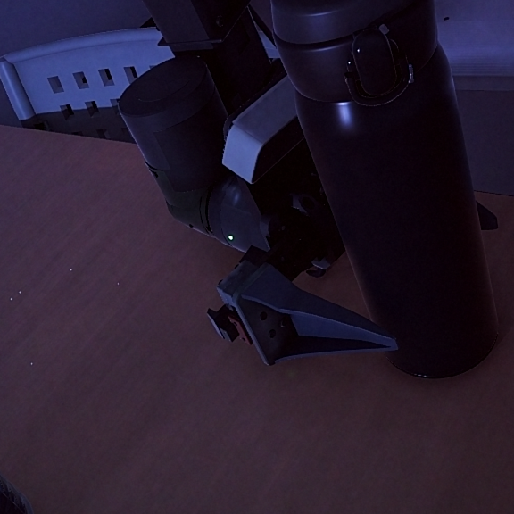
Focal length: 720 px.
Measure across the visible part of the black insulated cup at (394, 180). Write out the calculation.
Actual size: about 6.3 cm
Edges: (326, 197), (468, 162)
Size in pixels = sqrt((468 - 326)^2 + (197 - 162)^2) = 146 px
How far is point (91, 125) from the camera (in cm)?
81.3
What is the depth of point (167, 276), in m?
0.53
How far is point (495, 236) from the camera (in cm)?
44.7
